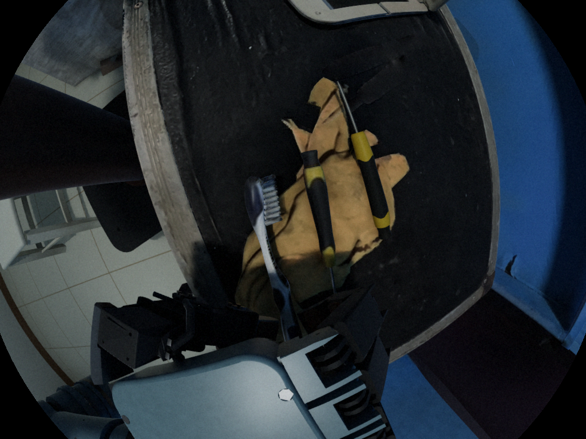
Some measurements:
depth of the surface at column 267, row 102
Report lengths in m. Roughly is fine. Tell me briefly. Somewhere near 0.16m.
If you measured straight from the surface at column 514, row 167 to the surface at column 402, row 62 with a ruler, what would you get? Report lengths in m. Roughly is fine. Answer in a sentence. My estimate is 0.33m.
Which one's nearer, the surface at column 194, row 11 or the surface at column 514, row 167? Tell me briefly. the surface at column 194, row 11
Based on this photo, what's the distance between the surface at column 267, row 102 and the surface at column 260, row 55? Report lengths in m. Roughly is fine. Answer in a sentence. It comes to 0.05m.
